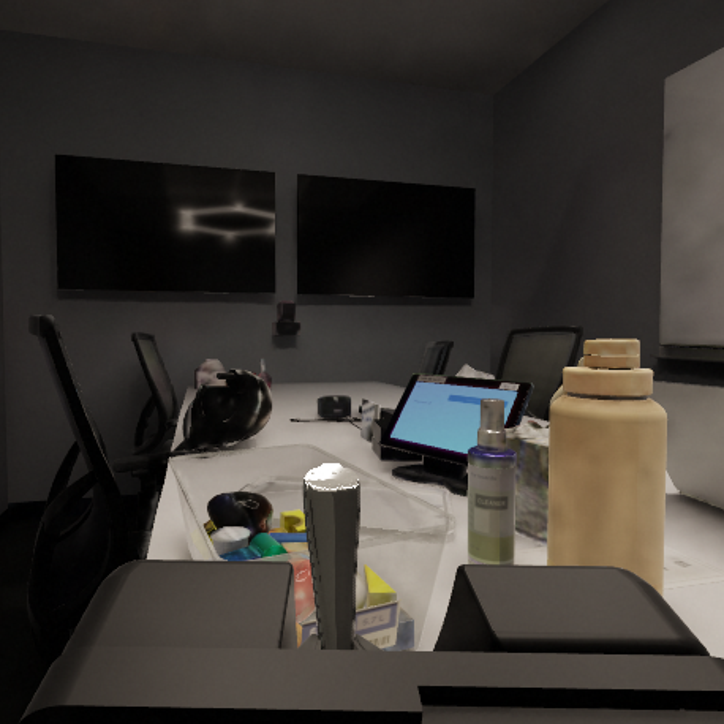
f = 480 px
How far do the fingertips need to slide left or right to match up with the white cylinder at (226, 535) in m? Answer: Left by 0.10 m
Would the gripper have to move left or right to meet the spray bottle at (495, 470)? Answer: Right
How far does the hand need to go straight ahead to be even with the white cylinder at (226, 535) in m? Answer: 0.32 m
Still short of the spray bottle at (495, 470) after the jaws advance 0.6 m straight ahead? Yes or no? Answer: No
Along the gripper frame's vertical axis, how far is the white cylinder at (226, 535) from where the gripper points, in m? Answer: Down by 0.23 m
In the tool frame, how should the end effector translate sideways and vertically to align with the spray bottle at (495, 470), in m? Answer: Right by 0.19 m and down by 0.15 m
